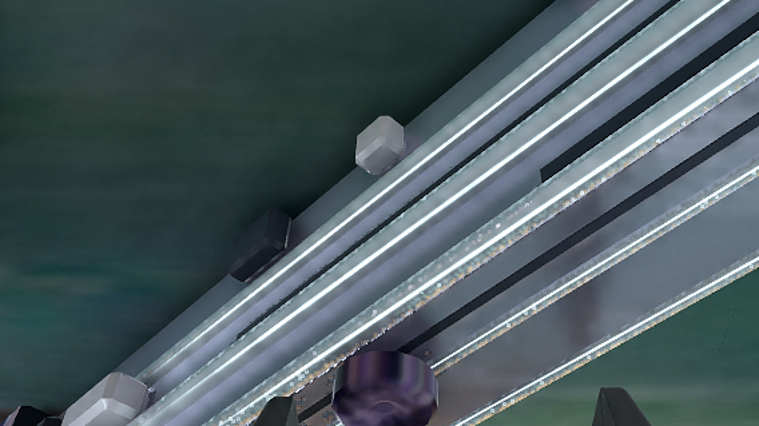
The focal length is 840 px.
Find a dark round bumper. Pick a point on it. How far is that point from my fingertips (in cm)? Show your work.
Where the fingertips would meet: pixel (445, 418), depth ≈ 11.9 cm
Dark round bumper: pixel (406, 397), depth ≈ 11.7 cm
Forward = object depth − fingertip depth = 11.7 − 11.9 = -0.2 cm
Right of the fingertips ≈ -0.5 cm
Down from the fingertips ≈ -0.3 cm
Distance = √(forward² + right² + down²) = √((-0.2)² + (-0.5)² + (-0.3)²) = 0.6 cm
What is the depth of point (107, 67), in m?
0.144
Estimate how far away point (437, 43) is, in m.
0.141
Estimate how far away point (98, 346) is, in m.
0.195
